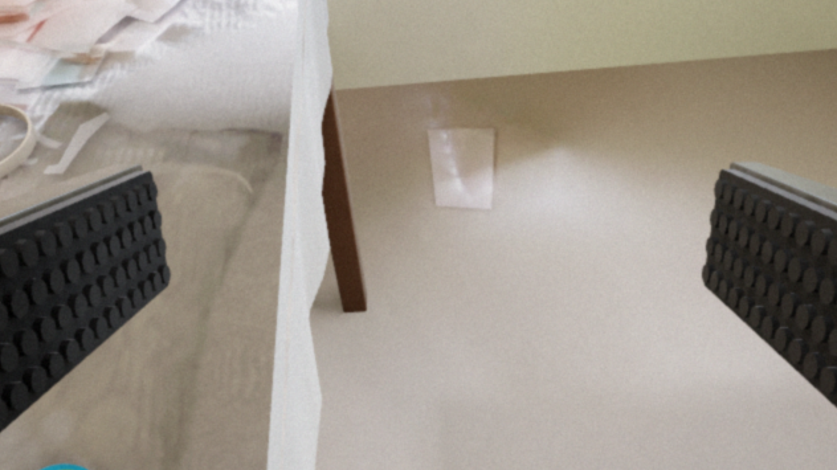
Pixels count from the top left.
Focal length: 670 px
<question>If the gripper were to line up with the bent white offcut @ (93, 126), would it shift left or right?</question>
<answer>Left</answer>
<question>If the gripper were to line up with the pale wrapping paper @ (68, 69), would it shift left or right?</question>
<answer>Left</answer>
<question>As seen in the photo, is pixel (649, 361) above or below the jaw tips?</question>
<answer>Below</answer>
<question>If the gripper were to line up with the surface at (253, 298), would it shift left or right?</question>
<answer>Left</answer>
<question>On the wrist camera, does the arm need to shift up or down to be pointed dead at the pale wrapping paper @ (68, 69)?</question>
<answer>Up</answer>
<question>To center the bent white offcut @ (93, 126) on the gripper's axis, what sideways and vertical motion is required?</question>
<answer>22.1 cm left and 1.9 cm down</answer>
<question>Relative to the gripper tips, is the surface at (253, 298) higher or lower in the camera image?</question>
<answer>Lower</answer>
